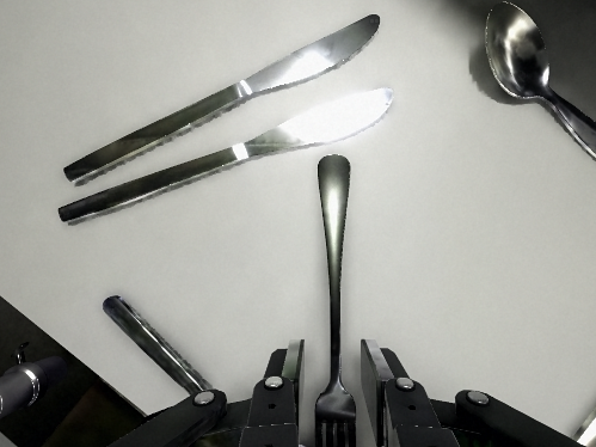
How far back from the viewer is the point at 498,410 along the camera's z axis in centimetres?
7.0

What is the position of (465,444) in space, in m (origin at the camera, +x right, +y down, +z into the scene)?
(0.045, 0.058, 0.071)

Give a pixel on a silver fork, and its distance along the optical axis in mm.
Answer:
[333,402], 164 mm

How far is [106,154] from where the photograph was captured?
0.180m

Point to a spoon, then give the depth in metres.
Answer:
(520, 51), 0.157 metres

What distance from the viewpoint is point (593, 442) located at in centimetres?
15.0

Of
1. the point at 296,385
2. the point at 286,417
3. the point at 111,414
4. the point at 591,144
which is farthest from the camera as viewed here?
the point at 111,414

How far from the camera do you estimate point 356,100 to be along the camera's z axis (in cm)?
16.8

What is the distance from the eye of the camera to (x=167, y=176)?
17.7 cm

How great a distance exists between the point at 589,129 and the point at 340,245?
16.8 centimetres

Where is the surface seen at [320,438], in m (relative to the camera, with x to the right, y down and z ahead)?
(0.015, 0.126, 0.166)

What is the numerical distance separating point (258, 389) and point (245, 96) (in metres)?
0.158

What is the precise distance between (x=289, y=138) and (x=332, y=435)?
180 millimetres

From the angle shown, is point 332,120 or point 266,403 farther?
point 332,120

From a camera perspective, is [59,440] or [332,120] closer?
[332,120]

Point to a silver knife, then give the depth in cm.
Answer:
(116, 149), 18.0 cm

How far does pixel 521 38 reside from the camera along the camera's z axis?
154mm

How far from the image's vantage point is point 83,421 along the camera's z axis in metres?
0.478

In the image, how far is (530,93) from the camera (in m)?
0.158
